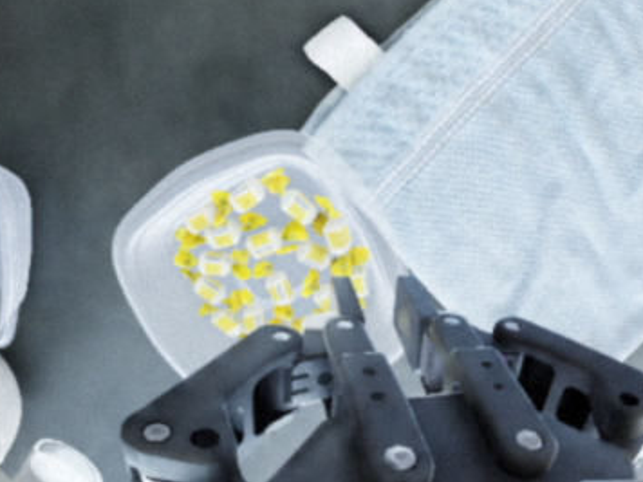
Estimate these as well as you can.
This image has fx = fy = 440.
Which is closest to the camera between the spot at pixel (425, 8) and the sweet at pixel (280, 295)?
The spot at pixel (425, 8).
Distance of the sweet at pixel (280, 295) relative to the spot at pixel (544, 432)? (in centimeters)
24.8cm.
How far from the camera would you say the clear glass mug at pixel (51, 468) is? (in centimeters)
37.1cm.
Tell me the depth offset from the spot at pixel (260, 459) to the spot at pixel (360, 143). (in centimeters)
-11.1cm.
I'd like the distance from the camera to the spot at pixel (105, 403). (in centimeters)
37.8cm.
